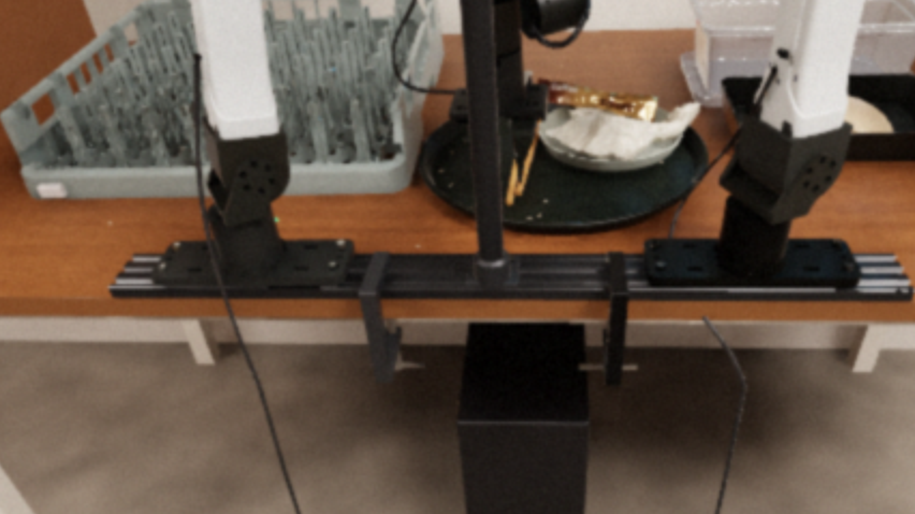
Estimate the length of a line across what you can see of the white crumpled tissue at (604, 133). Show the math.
Physical size ≈ 17.1 cm
Edge pixels: (547, 136), (682, 131)
Size in the image = √((682 - 547)² + (136 - 131)²) = 135 px
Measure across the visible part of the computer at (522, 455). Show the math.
Physical size ≈ 18.8 cm
Edge pixels: (459, 455), (587, 455)
Size in the image = 587 - 459 = 128 px
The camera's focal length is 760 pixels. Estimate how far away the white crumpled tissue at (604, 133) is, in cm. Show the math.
Distance from the camera = focal length · physical size / size in the image = 760 · 17.1 / 135 = 96.3 cm
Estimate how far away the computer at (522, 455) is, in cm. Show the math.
Distance from the camera = focal length · physical size / size in the image = 760 · 18.8 / 128 = 111.6 cm
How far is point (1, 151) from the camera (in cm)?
107.4
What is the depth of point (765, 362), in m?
1.757
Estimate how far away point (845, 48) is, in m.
0.601
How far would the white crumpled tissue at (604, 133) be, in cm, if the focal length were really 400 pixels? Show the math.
Distance from the camera = focal length · physical size / size in the image = 400 · 17.1 / 135 = 50.7 cm
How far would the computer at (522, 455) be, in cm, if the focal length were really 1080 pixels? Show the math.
Distance from the camera = focal length · physical size / size in the image = 1080 · 18.8 / 128 = 158.6 cm
